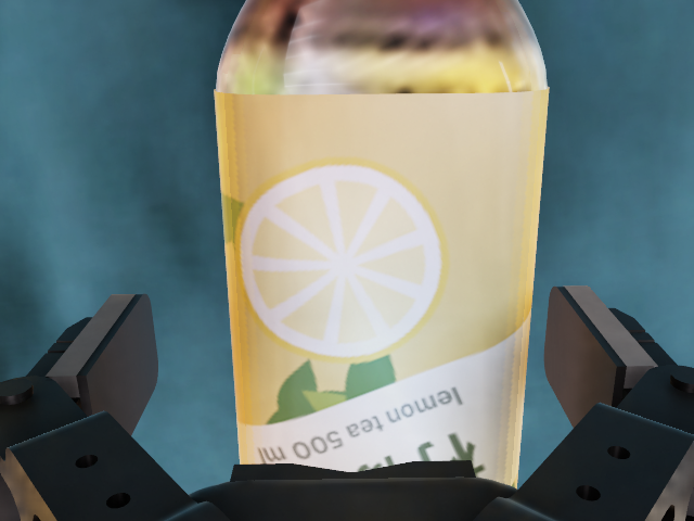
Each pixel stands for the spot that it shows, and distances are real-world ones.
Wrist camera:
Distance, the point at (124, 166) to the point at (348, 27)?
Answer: 86mm
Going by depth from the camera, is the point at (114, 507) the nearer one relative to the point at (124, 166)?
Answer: yep
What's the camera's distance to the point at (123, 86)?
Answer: 167mm
